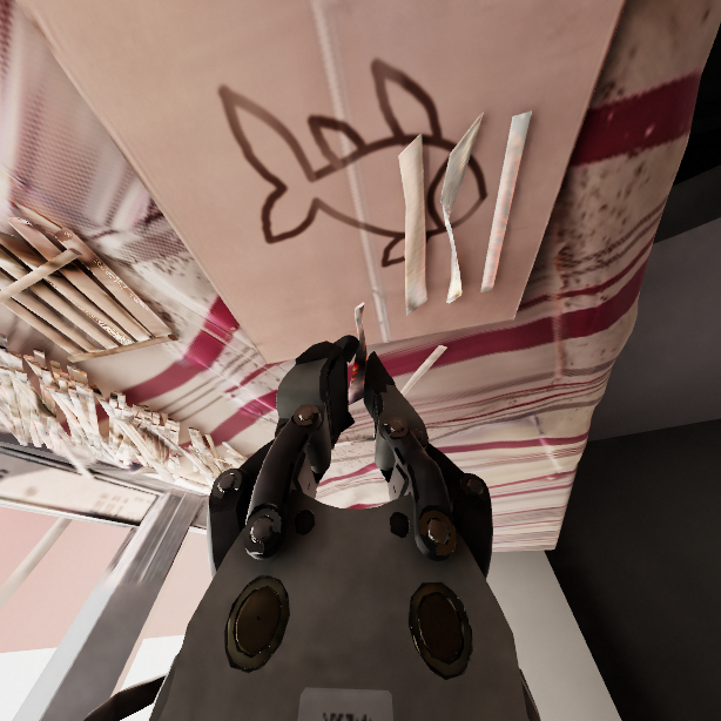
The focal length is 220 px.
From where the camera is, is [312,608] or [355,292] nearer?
[312,608]

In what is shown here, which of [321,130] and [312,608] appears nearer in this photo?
[312,608]

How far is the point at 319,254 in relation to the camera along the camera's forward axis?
11.6cm

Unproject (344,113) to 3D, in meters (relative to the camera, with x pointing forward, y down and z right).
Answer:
(0.081, -0.095, -0.007)

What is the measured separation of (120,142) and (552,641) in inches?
58.26

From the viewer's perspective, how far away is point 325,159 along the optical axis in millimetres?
90

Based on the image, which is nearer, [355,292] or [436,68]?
[436,68]

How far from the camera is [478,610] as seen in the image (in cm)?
5.0

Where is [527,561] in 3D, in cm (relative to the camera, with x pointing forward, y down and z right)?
(92.8, 81.9, 68.0)

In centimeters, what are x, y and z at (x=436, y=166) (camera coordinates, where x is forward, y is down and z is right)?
(9.2, -8.3, 3.1)

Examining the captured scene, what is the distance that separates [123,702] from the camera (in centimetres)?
6.2

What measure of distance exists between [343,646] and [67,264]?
0.739 feet

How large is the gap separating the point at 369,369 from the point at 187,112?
5.01 inches

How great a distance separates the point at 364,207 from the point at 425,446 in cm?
11.0

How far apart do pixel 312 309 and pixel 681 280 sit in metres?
1.51

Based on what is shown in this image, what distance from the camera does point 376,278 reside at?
126 mm

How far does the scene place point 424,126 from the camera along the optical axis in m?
0.08

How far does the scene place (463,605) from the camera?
0.05 meters

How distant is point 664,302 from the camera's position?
3.110 ft

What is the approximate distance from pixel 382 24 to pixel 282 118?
1.65 inches

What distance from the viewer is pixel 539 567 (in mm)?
904
